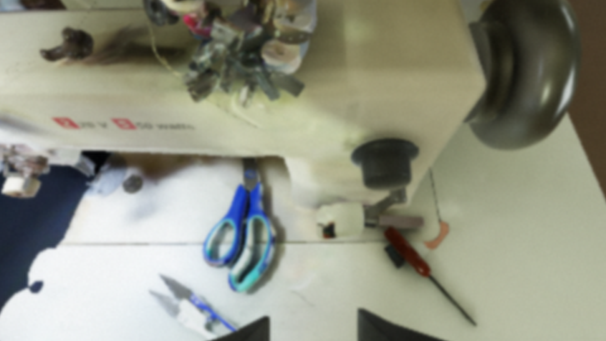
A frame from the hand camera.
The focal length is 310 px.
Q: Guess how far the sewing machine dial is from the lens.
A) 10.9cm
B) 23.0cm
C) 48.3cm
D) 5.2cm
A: B
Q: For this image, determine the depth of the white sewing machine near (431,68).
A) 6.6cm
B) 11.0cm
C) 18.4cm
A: C
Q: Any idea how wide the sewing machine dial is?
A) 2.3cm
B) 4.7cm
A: B
